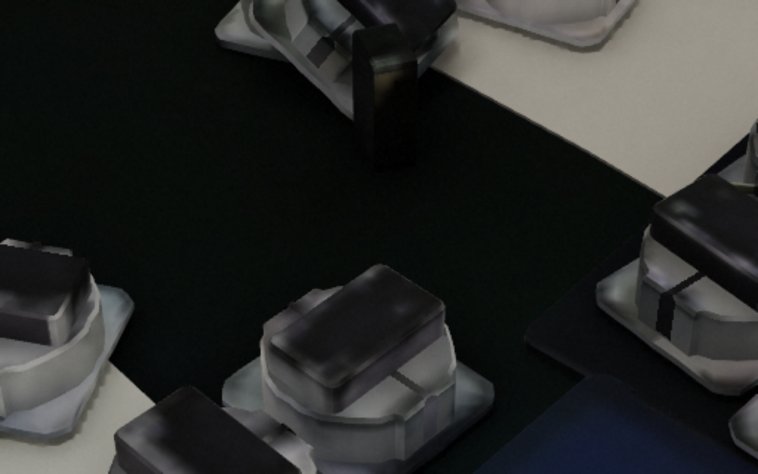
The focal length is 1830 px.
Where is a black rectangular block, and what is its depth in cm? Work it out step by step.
Location: (372, 107)
Endpoints: (384, 23), (384, 167)
Span in the image = 167 - 23 = 144 px
Actual span ≈ 3.9 cm
Depth = focal length × actual span / span in the image = 1830 × 3.9 / 144 = 49.6 cm
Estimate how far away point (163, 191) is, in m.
0.493
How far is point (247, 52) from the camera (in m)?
0.538
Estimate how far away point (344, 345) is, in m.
0.410
